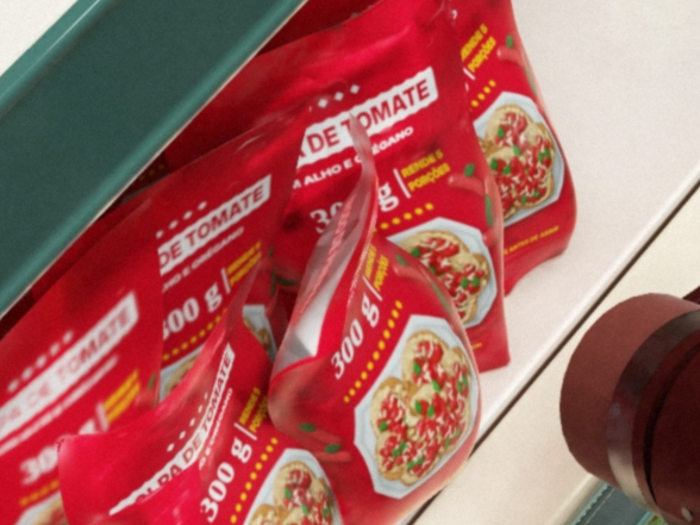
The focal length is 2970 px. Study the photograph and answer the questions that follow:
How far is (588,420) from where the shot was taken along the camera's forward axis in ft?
3.096

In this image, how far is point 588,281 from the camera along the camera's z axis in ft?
3.708

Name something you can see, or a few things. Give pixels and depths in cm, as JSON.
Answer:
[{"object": "red sauce pouch", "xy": [385, 395], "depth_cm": 101.5}]

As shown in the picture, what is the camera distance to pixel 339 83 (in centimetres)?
99.6

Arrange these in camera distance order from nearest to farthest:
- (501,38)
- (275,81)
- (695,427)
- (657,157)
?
(695,427) → (275,81) → (501,38) → (657,157)

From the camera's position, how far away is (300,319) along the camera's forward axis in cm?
95.4

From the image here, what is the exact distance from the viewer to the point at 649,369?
92.1 centimetres

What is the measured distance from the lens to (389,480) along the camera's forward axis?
40.64 inches

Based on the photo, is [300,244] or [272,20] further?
[300,244]

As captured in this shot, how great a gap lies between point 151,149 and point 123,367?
0.254 metres

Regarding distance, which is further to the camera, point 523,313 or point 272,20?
point 523,313

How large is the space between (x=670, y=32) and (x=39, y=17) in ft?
1.805

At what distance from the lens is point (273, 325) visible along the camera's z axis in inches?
41.38

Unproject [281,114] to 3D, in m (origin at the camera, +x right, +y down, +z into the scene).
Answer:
(-0.022, -0.048, 0.965)

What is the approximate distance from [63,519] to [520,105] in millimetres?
228

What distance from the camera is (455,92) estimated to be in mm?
1021

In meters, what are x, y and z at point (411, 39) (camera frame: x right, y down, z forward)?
(0.021, -0.075, 0.997)
